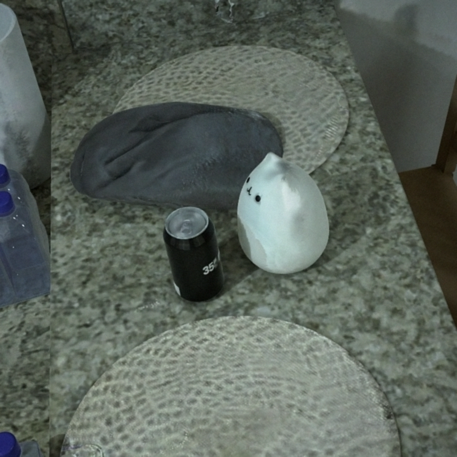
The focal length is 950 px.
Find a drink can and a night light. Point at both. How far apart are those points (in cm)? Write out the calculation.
Drink can: pixel (202, 257), depth ≈ 118.4 cm
Night light: pixel (271, 200), depth ≈ 118.5 cm
Gap in the image plane ≈ 11.1 cm
Depth gap = 118.5 - 118.4 = 0.1 cm
Straight-line distance = √(gap in the image plane² + depth gap²) = √(11.1² + 0.1²) = 11.1 cm
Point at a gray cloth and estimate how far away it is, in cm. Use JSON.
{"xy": [188, 157], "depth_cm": 134.8}
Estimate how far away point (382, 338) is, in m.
1.173
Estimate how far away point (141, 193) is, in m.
1.326
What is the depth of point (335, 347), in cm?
116.7
